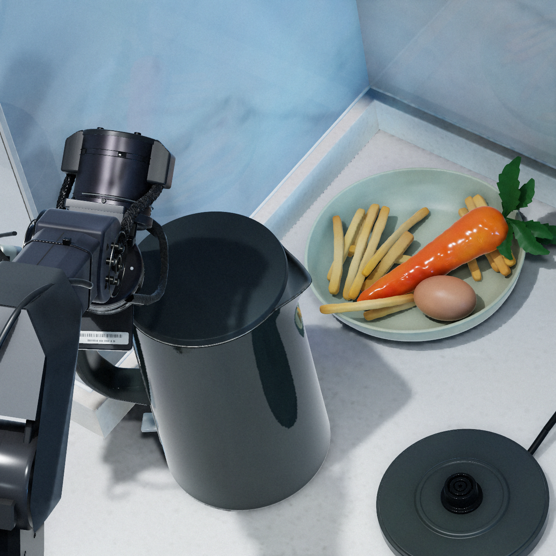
Q: what is distance of point [403, 258] to the camera
Report lengths in centimetres.
A: ~200 centimeters.
Q: The electric kettle at [227, 404] — depth? Report lengths in centimetres.
A: ~176 centimeters.
Q: Give the depth of the yellow french fry at [324, 308] relative to the camera. Report lengths in centimetres.
A: ~193 centimeters.
Q: How much distance lies between the yellow french fry at [324, 308] and the electric kettle at [227, 404], point to point? Report lengths in centimetres.
A: ~20 centimeters.
